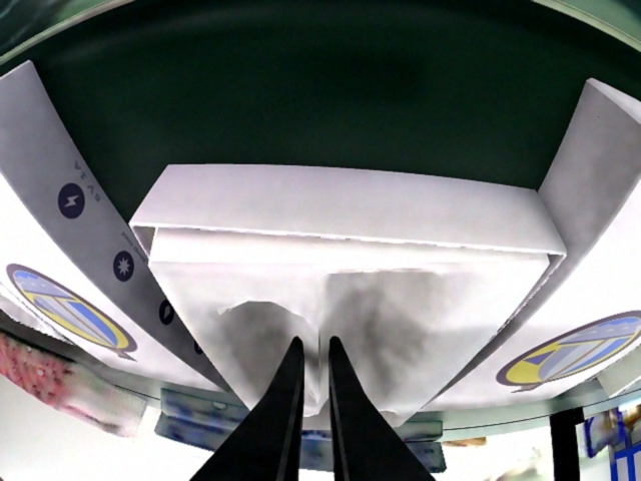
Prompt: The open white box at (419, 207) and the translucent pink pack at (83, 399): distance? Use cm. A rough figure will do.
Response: The actual distance between the open white box at (419, 207) and the translucent pink pack at (83, 399) is close to 78cm.

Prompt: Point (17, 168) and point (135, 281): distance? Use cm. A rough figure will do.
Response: The actual distance between point (17, 168) and point (135, 281) is close to 6cm.

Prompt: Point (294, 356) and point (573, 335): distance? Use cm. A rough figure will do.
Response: The actual distance between point (294, 356) and point (573, 335) is close to 10cm.

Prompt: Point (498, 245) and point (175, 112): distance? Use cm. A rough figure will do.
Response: The actual distance between point (498, 245) and point (175, 112) is close to 8cm.

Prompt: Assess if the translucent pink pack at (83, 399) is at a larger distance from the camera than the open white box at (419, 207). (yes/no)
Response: yes

